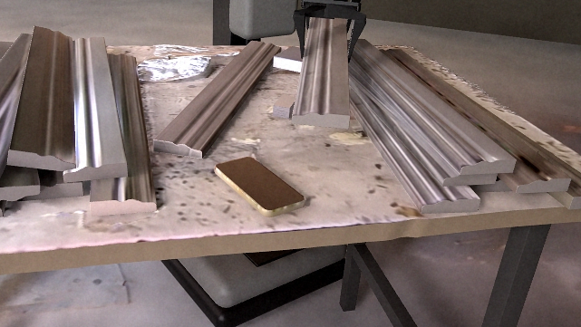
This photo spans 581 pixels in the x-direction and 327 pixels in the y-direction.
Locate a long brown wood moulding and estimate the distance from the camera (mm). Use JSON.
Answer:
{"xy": [205, 108], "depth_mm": 921}

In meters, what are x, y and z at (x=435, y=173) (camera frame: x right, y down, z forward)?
(0.196, 0.014, 0.749)

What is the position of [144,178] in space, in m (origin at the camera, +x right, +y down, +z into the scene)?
(-0.186, 0.020, 0.708)

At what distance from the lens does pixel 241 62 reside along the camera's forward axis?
3.800 ft

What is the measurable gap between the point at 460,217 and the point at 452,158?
3.18 inches

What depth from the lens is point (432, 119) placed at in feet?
2.760

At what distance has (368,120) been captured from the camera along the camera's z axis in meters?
0.939

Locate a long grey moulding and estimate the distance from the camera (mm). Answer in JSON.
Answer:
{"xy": [95, 102], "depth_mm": 852}

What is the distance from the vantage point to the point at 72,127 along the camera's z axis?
766mm

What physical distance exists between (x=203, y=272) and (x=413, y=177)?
948mm

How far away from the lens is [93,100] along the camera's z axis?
862 millimetres

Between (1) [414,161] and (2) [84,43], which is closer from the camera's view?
(1) [414,161]

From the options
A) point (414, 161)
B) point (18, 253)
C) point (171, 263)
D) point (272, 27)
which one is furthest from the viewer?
point (171, 263)

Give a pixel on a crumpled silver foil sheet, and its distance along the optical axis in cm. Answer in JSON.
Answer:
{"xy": [169, 67], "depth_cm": 112.3}

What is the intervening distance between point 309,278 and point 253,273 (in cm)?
21.3

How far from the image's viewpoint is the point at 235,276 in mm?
1533

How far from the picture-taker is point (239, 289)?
1.519 m

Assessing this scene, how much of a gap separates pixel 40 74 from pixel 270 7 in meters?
0.664

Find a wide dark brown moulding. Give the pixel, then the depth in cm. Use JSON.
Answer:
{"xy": [39, 111], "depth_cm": 76.0}

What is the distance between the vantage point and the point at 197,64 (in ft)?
3.695
